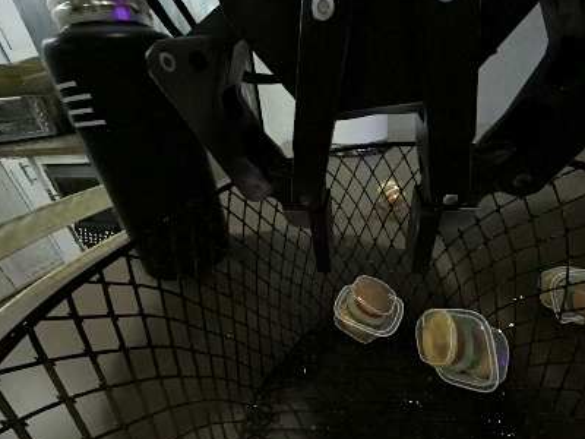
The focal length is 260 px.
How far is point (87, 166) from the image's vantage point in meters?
1.334

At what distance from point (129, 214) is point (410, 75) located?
0.219 m

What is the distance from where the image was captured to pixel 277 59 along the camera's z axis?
0.075m

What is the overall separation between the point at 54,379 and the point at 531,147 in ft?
0.442

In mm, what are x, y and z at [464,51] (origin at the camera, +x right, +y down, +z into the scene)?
(40, -39, 61)

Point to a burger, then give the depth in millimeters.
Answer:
(373, 306), 145 millimeters

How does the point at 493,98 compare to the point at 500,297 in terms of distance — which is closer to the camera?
the point at 500,297

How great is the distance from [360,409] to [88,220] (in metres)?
1.871

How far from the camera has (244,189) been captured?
10.3cm

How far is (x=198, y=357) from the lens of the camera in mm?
169

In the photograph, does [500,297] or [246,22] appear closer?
[246,22]

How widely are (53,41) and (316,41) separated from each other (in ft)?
0.627

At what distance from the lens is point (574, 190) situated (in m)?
0.315

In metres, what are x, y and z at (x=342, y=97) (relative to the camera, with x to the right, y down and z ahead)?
(0.015, -0.036, 0.078)

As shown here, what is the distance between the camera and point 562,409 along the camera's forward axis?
0.121 meters

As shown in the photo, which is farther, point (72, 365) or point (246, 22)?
point (72, 365)

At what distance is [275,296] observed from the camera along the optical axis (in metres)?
0.212

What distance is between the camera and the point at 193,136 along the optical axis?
21.5cm
